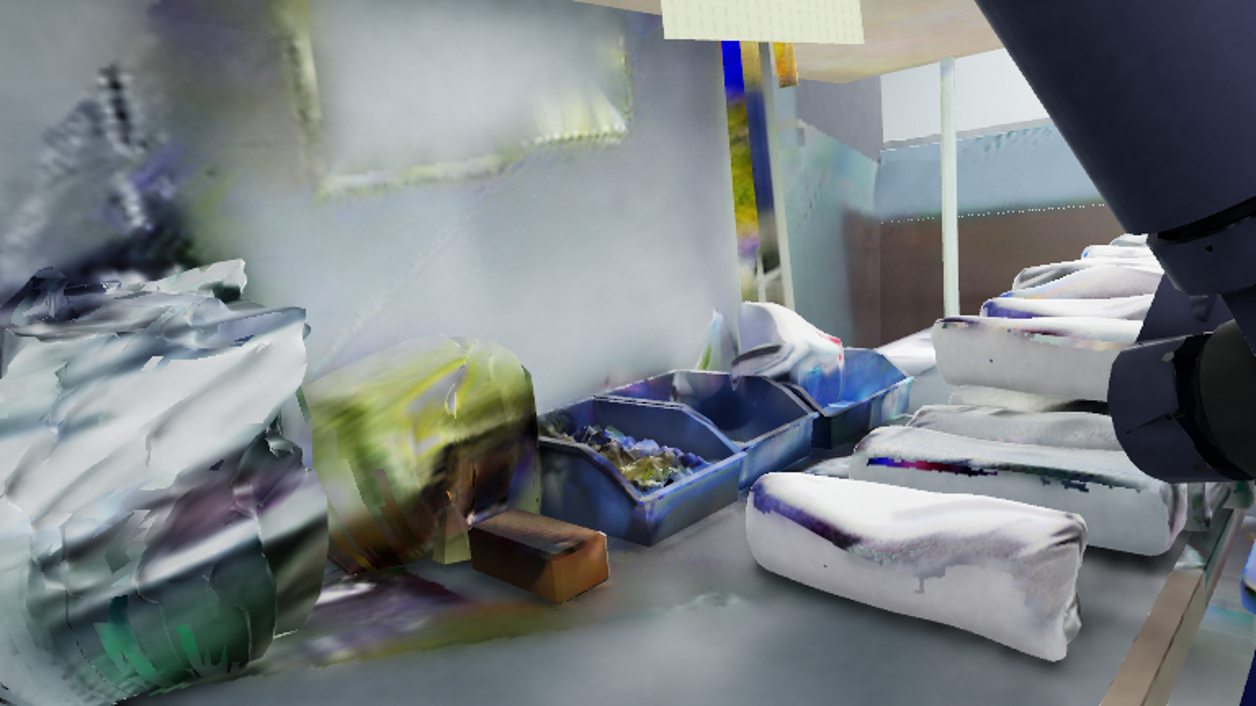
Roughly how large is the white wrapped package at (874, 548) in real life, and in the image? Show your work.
Actual size ≈ 19.9 cm
Endpoints: (745, 522), (1077, 590)
Size in the image = √((1077 - 745)² + (590 - 522)²) = 339 px
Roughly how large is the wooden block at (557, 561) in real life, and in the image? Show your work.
Actual size ≈ 11.0 cm
Endpoints: (467, 535), (609, 576)
Size in the image = √((609 - 467)² + (576 - 535)²) = 148 px
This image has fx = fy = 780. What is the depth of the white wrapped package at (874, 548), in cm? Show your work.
Distance from the camera = focal length × actual size / size in the image = 780 × 19.9 / 339 = 45.8 cm
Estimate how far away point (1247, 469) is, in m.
0.302
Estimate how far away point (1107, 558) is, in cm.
50.1
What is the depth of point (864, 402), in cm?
80.9
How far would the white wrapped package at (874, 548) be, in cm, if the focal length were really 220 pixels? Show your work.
Distance from the camera = focal length × actual size / size in the image = 220 × 19.9 / 339 = 12.9 cm
